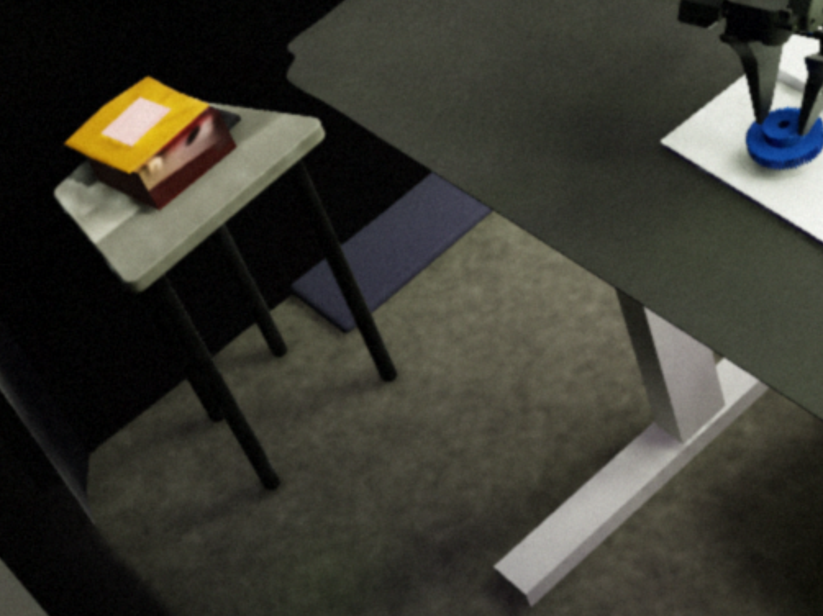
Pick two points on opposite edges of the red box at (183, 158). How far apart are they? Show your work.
Physical size ≈ 16.8 cm
Opposite edges: (111, 187), (232, 139)
Size in pixels = sqrt((232 - 111)^2 + (187 - 139)^2) = 130 px
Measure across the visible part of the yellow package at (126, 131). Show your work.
Physical size ≈ 13.9 cm
Opposite edges: (93, 160), (175, 90)
Size in pixels = sqrt((175 - 93)^2 + (160 - 90)^2) = 108 px
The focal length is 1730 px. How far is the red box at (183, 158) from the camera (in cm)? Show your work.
Depth = focal length * physical size / size in pixels = 1730 * 16.8 / 130 = 223.6 cm
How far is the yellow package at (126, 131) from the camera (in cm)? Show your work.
Depth = focal length * physical size / size in pixels = 1730 * 13.9 / 108 = 222.7 cm
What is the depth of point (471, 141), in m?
1.53
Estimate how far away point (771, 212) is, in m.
1.36
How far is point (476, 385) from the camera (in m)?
2.47
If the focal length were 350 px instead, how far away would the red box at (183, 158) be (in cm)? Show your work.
Depth = focal length * physical size / size in pixels = 350 * 16.8 / 130 = 45.2 cm
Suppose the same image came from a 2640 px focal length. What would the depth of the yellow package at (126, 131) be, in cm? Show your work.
Depth = focal length * physical size / size in pixels = 2640 * 13.9 / 108 = 339.8 cm
